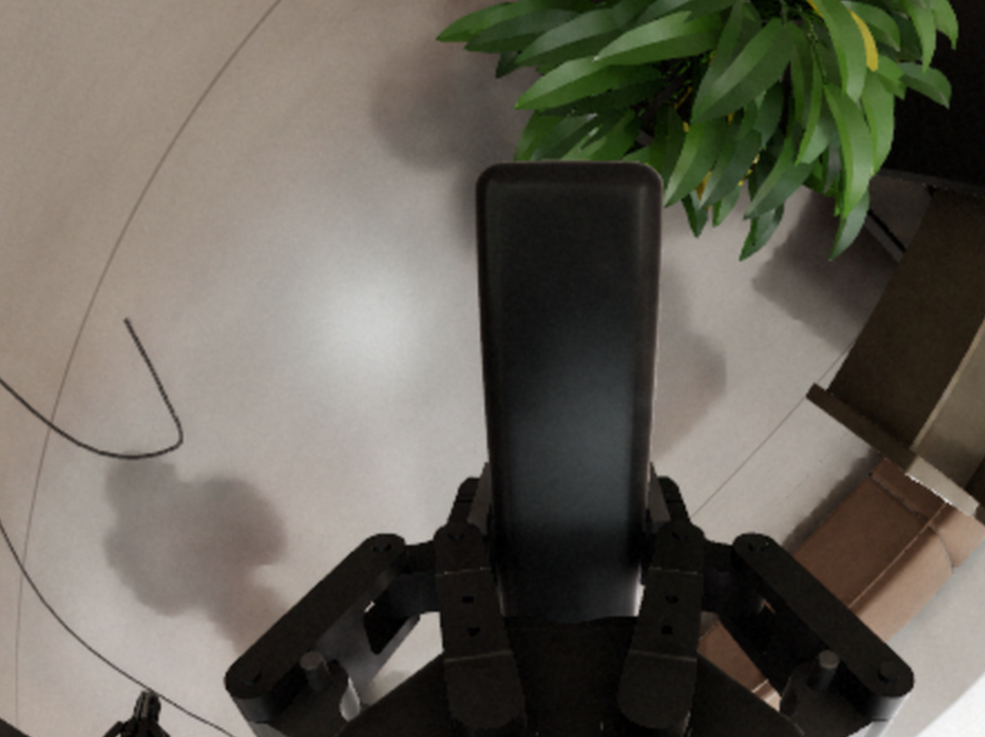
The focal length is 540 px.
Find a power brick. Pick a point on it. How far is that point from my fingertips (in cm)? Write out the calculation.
Where the fingertips would meet: pixel (568, 495), depth ≈ 16.9 cm
Power brick: pixel (548, 244), depth ≈ 10.4 cm
Ahead = object depth - fingertip depth = 10.4 - 16.9 = -6.5 cm
Right of the fingertips ≈ -0.4 cm
Down from the fingertips ≈ -6.0 cm
Total distance = sqrt(ahead^2 + right^2 + down^2) = sqrt((-6.5)^2 + (-0.4)^2 + (-6.0)^2) = 8.9 cm
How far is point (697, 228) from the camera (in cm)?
45.6
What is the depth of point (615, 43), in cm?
23.5
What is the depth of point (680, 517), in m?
0.145
